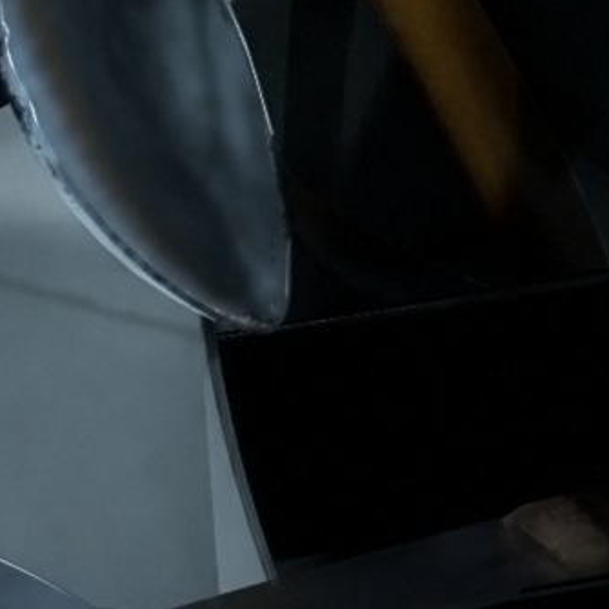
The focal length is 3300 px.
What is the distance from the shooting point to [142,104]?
1.682ft

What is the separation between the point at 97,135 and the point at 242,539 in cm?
6.7

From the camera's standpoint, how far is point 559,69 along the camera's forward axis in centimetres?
62.2

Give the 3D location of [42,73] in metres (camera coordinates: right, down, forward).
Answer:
(-0.038, -0.034, 0.481)

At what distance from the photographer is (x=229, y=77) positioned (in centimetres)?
53.3

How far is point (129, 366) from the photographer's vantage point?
2.240 ft

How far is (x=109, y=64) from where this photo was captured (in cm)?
50.7

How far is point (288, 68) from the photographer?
59.4cm

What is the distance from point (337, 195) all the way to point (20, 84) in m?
0.199

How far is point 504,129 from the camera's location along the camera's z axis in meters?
0.597

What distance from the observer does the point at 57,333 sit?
686mm

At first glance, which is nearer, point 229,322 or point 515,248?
point 229,322

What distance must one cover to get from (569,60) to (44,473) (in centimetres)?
14.0

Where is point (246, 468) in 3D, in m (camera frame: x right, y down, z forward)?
(-0.011, 0.030, 0.599)

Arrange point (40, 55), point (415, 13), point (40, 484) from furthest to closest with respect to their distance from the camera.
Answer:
point (40, 484) → point (415, 13) → point (40, 55)

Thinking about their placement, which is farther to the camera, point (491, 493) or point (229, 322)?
point (491, 493)
